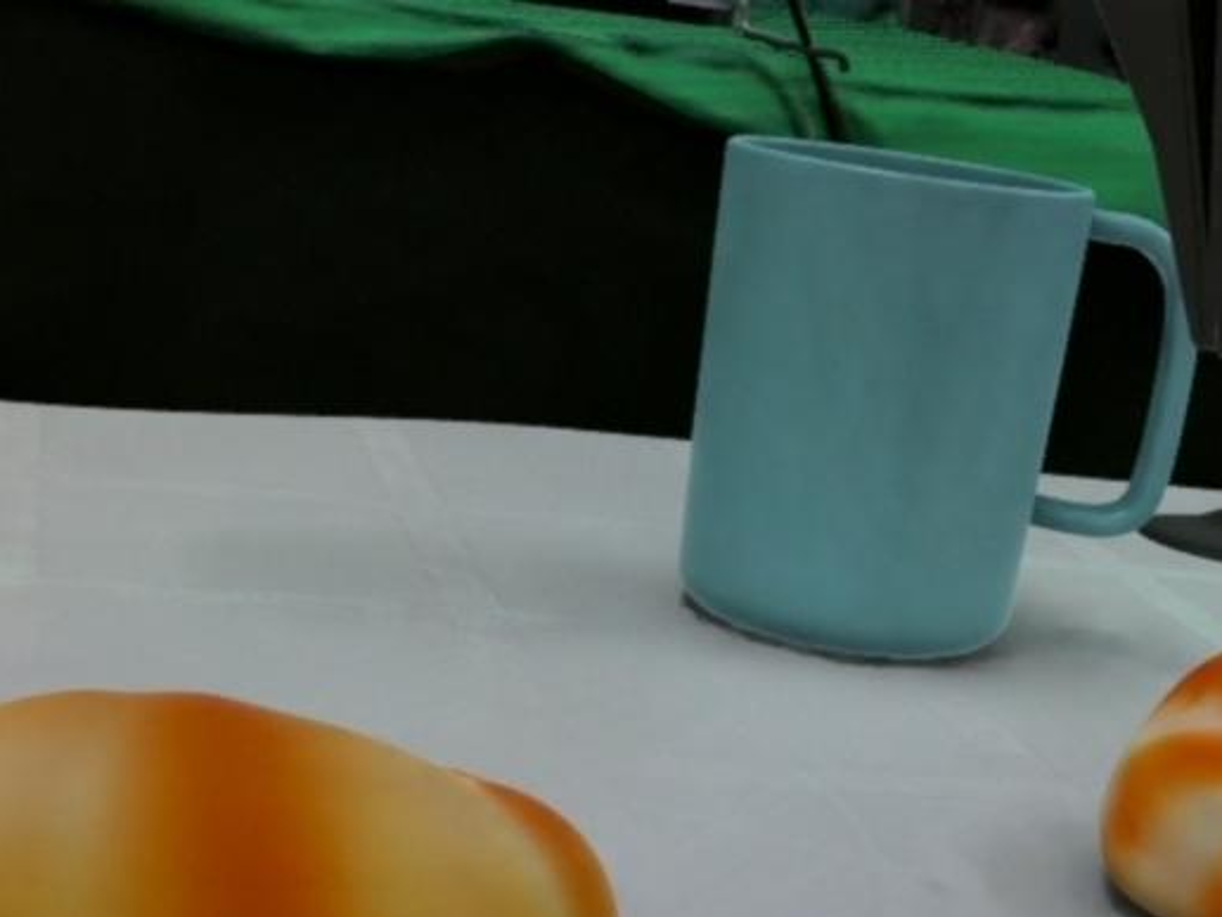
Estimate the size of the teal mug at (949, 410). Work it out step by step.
Real size: about 10.3 cm
Edges: (698, 381), (1179, 437)
Size in the image = sqrt((1179 - 698)^2 + (437 - 381)^2) = 484 px
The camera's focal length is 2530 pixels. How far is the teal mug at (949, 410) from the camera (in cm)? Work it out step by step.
Distance = focal length * real size / size in the image = 2530 * 10.3 / 484 = 53.8 cm
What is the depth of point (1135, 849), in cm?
38.1
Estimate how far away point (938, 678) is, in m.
0.507
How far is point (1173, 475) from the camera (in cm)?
100.2
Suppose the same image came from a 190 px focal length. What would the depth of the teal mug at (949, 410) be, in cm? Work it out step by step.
Distance = focal length * real size / size in the image = 190 * 10.3 / 484 = 4.0 cm
